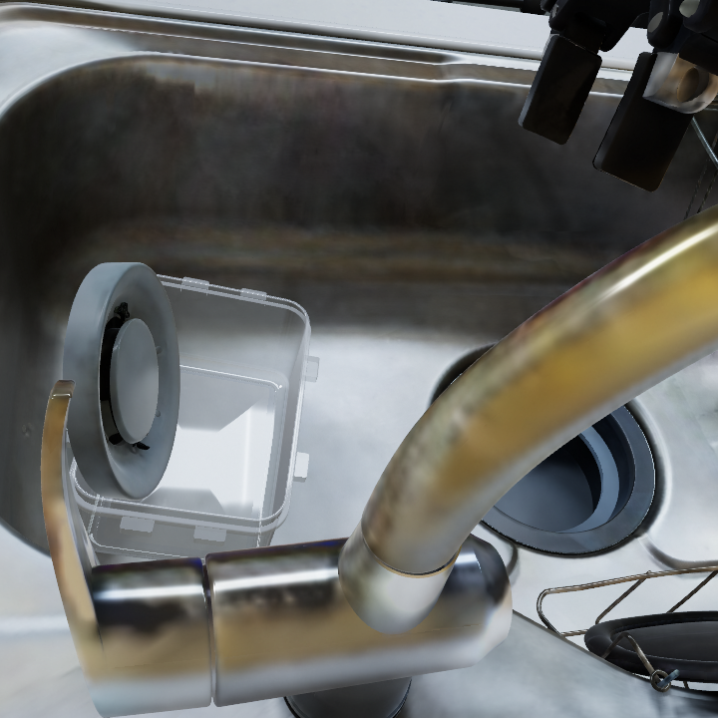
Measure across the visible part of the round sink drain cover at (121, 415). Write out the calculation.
True span ≈ 13.5 cm
Edge pixels: (121, 262), (121, 499)
Apparent span = 499 - 262 = 237 px
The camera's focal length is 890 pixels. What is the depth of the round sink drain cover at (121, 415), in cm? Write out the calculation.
Depth = focal length * true span / apparent span = 890 * 13.5 / 237 = 50.7 cm
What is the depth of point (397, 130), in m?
0.67
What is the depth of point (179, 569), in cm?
27.2
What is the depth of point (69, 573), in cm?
25.0
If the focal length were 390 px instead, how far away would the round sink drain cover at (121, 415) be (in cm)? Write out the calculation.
Depth = focal length * true span / apparent span = 390 * 13.5 / 237 = 22.2 cm
